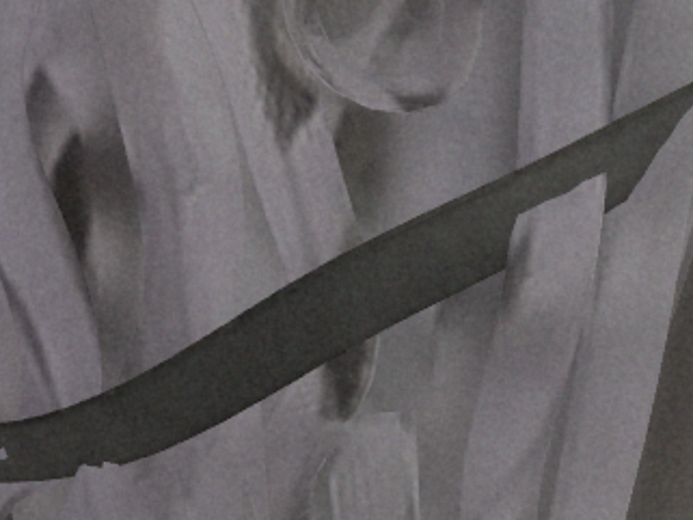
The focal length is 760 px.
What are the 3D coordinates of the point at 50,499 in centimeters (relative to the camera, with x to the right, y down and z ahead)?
(-4.5, 3.6, 10.5)

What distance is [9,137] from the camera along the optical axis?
8.3 centimetres

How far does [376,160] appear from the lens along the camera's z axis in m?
0.090

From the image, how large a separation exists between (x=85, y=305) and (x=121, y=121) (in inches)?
0.97

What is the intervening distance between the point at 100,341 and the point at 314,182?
0.037 m

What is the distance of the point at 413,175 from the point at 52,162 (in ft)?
0.144

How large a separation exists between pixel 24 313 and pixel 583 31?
7.5 centimetres

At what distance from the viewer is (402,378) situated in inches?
3.83

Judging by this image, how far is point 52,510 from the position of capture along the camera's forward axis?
10.6 cm

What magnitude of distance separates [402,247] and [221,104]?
25 mm

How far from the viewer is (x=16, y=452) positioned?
98 millimetres

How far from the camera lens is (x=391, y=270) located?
0.279ft

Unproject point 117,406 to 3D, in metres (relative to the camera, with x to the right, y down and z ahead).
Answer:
(-0.028, 0.018, 0.089)

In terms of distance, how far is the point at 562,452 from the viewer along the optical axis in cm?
10.3

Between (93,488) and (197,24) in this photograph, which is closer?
(197,24)

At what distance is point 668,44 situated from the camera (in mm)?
85

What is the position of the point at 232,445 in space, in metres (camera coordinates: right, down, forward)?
(-0.015, 0.023, 0.093)

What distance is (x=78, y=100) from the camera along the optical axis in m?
0.085

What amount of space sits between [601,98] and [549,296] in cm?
2.5
